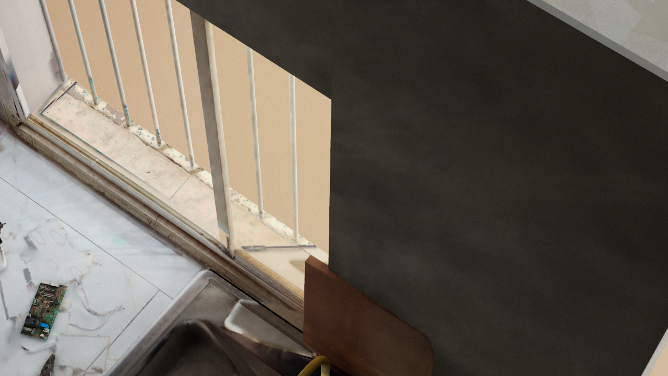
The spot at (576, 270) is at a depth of 2.23 metres.
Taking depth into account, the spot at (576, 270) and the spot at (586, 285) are 0.04 metres apart.
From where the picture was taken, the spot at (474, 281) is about 2.49 metres away.
